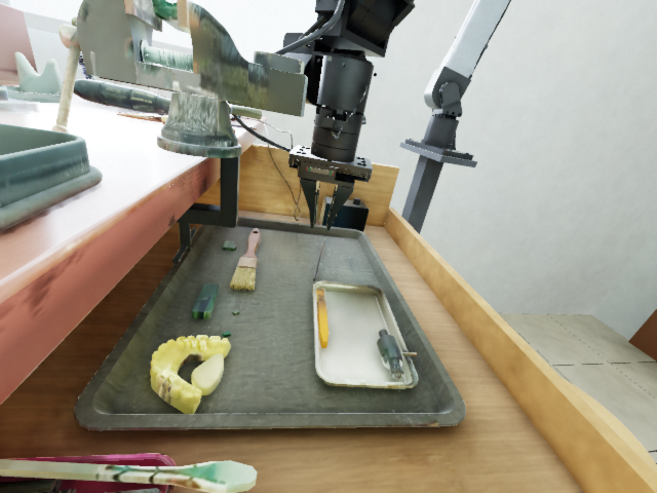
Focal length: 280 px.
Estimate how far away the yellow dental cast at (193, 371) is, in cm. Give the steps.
True span ≈ 5.5 cm
Edges: (152, 359), (220, 380)
Apparent span = √((220 - 152)² + (380 - 359)²) = 71 px
Distance = focal length · true span / apparent span = 280 · 5.5 / 71 = 21.7 cm
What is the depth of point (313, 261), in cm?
43.4
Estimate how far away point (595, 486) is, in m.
0.20
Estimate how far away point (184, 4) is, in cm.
17.8
